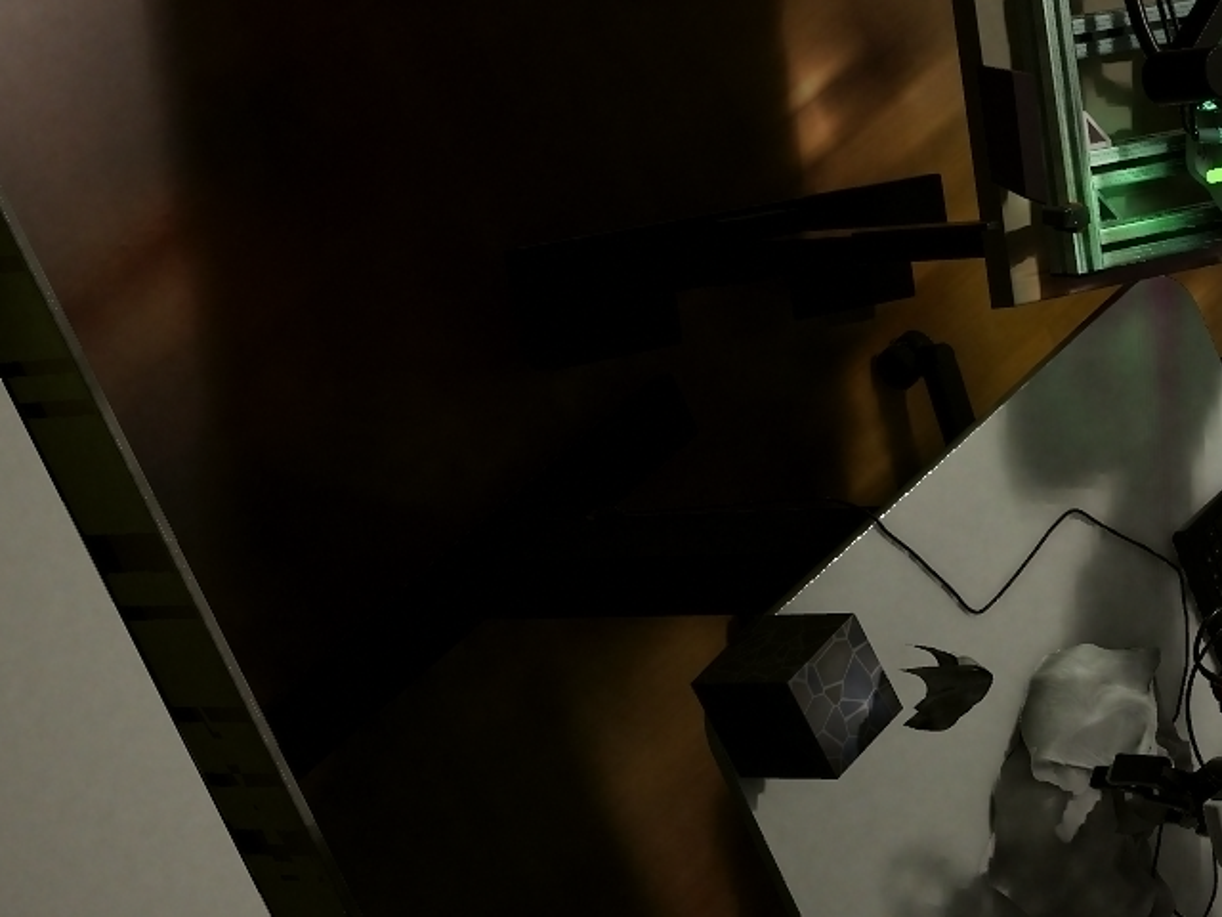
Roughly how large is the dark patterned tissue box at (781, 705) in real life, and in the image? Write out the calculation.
True size ≈ 16.0 cm
Edges: (720, 738), (876, 655)
Size in the image = √((876 - 720)² + (738 - 655)²) = 177 px
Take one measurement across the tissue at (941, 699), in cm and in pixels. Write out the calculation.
True size ≈ 7.5 cm
Edges: (935, 731), (951, 651)
Size in the image = √((951 - 935)² + (731 - 651)²) = 82 px
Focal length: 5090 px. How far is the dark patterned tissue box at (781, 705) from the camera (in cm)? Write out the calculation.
Depth = focal length × true size / size in the image = 5090 × 16.0 / 177 = 460.1 cm
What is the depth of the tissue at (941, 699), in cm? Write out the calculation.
Depth = focal length × true size / size in the image = 5090 × 7.5 / 82 = 465.5 cm
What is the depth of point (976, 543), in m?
4.801
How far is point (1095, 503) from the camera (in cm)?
492.1
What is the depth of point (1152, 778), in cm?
467.7
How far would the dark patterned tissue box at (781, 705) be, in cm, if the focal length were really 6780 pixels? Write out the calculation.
Depth = focal length × true size / size in the image = 6780 × 16.0 / 177 = 612.9 cm
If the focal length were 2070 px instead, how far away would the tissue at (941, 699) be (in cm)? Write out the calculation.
Depth = focal length × true size / size in the image = 2070 × 7.5 / 82 = 189.3 cm
